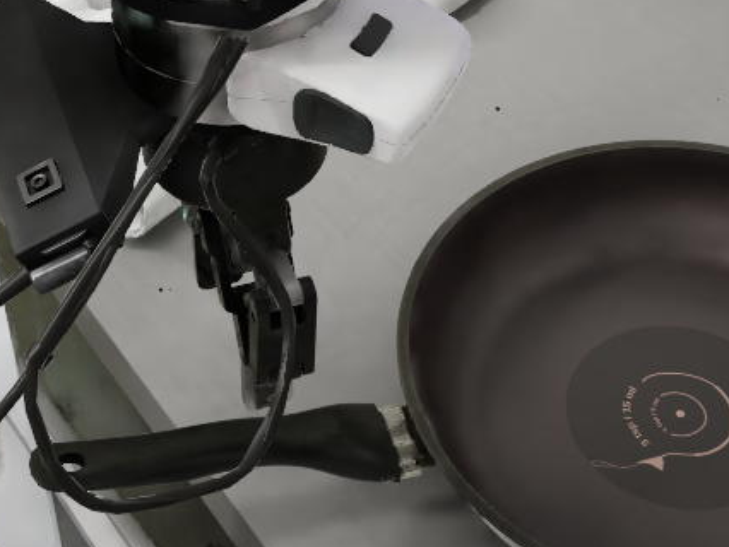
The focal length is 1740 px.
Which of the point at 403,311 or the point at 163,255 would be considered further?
the point at 163,255

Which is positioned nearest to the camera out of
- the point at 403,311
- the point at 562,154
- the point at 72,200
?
the point at 72,200

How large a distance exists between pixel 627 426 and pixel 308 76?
0.409 metres

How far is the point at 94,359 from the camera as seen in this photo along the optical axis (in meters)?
1.203

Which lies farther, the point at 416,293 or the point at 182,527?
the point at 182,527

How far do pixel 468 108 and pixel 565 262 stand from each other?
0.146m

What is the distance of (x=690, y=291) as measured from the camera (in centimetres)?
101.1

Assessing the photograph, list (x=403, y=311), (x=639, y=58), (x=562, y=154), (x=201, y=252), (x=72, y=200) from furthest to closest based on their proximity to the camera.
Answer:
(x=639, y=58), (x=562, y=154), (x=403, y=311), (x=201, y=252), (x=72, y=200)

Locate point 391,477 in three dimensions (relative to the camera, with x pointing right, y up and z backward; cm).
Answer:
(1.3, -10.2, -87.1)

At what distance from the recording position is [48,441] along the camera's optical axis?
0.572 meters

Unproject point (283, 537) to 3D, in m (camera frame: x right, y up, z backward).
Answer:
(-0.042, -0.136, -0.897)

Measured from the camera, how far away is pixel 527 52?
1.151 metres

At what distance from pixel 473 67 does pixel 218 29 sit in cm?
56.3

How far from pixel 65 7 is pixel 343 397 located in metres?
0.358

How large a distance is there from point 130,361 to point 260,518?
12.8 centimetres

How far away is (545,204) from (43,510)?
981 mm

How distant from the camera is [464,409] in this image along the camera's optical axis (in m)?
0.948

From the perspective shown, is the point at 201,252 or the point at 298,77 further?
the point at 201,252

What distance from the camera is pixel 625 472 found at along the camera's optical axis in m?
0.925

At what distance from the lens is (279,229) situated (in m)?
0.682

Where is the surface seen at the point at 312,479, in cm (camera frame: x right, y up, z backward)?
(-2.8, -10.9, -92.1)

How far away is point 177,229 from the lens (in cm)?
103.7

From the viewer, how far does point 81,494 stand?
0.579m
